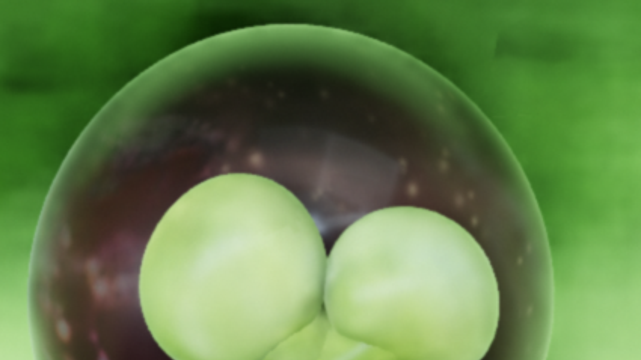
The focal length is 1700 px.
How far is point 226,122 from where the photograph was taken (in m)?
0.186

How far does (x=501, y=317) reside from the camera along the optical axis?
191mm

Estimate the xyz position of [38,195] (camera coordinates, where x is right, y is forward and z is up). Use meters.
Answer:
(-0.039, 0.237, -0.002)

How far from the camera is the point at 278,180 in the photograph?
18.2 centimetres

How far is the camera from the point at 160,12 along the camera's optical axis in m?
0.224

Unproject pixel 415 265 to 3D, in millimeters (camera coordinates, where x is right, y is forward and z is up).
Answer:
(10, 171, -9)

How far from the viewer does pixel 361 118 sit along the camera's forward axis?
0.187 m

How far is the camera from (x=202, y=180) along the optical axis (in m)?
0.184

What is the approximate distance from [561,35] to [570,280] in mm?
38

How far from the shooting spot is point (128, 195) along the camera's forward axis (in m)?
0.187

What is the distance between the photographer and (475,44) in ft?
0.740

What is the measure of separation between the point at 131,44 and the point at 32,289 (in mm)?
42
